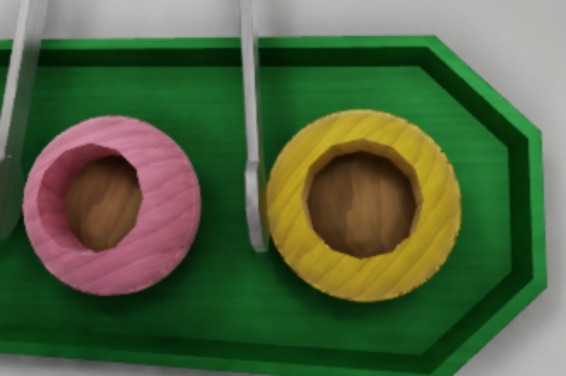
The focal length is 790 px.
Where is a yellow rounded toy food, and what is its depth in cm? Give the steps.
Pixel: (344, 193)
Endpoints: (265, 205), (461, 205)
Apparent span = 461 - 265 = 196 px
Actual span ≈ 3.5 cm
Distance from the camera = focal length * actual span / apparent span = 790 * 3.5 / 196 = 14.1 cm
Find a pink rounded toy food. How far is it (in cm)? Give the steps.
Pixel: (137, 228)
Endpoints: (111, 116), (111, 295)
Apparent span = 295 - 116 = 179 px
Actual span ≈ 3.5 cm
Distance from the camera = focal length * actual span / apparent span = 790 * 3.5 / 179 = 15.4 cm
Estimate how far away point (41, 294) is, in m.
0.17
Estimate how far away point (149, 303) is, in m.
0.17
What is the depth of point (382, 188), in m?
0.15
